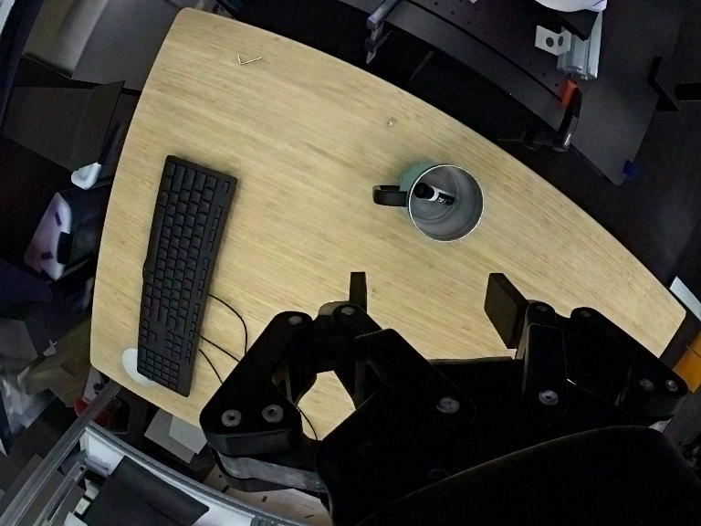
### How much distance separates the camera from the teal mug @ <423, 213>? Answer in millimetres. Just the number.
474

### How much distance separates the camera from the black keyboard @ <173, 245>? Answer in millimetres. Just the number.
487

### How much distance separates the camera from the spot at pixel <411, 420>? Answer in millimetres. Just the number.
73

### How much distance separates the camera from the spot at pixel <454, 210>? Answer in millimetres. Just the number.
459

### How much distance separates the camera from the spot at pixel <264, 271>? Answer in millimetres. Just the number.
521

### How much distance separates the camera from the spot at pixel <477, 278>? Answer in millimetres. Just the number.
518

